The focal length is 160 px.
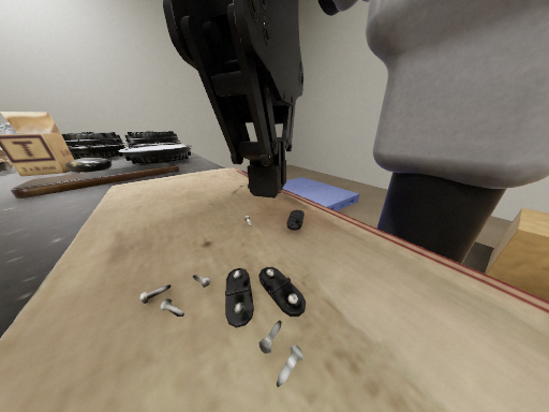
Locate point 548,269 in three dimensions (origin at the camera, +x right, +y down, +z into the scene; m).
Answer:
(1.381, 0.322, 0.823)

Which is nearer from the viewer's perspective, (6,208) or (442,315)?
(442,315)

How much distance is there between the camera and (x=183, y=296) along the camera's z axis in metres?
0.06

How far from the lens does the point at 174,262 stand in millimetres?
80

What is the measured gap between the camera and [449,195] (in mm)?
216

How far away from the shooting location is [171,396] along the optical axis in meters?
0.04

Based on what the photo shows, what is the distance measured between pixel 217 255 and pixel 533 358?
108mm

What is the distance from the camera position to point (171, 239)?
0.10 metres

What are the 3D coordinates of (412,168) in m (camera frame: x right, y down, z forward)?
(0.197, -0.053, 0.234)

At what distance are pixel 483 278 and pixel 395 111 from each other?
0.24 m

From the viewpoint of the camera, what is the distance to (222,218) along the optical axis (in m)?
0.12

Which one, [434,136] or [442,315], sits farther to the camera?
[434,136]

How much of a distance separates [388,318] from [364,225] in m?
0.06

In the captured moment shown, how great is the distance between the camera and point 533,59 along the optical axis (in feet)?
0.45

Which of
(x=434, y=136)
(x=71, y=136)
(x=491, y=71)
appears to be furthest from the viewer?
(x=71, y=136)

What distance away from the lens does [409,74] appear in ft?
0.68

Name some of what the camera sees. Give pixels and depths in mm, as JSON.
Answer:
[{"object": "black phone", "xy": [35, 185], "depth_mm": 186}, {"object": "small screw", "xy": [282, 377], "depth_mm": 41}, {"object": "cord clamp", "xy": [236, 296], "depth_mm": 60}, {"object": "white disc", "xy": [138, 153], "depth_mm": 321}, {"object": "brown cardboard box", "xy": [40, 158], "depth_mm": 280}]

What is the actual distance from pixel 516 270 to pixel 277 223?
5.237ft
